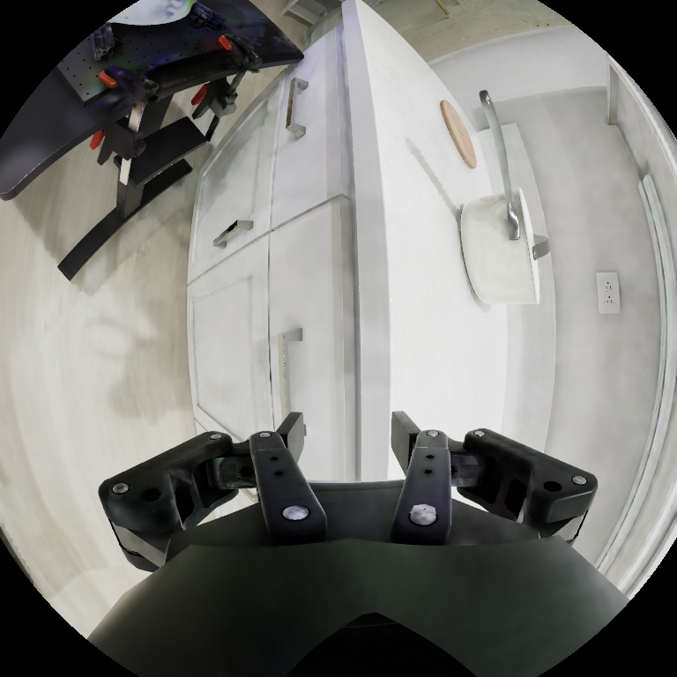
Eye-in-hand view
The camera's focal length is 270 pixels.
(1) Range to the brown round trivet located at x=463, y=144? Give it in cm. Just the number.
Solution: 44.7
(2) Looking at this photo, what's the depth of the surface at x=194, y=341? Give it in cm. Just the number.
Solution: 78.8
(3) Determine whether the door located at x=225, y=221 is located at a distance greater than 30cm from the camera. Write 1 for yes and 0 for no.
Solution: 1
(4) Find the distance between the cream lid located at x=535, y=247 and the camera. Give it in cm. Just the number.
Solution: 31.2
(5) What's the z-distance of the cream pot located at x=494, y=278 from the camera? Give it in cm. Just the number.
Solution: 35.6
